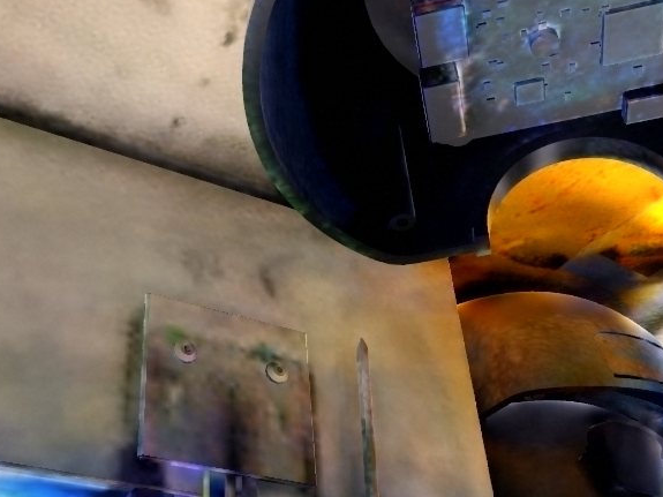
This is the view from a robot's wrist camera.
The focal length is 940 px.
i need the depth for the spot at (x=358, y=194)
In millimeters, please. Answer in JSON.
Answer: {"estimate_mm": 174}
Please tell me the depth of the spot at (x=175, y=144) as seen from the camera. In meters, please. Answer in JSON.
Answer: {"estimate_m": 0.206}
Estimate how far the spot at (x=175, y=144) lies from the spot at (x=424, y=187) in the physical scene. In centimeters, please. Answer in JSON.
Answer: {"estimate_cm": 5.8}
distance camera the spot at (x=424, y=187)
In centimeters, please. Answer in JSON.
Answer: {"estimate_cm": 18.2}
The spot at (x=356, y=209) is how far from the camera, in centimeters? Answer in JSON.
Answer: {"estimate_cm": 17.3}
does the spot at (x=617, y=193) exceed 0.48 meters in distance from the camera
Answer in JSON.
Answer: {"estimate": false}
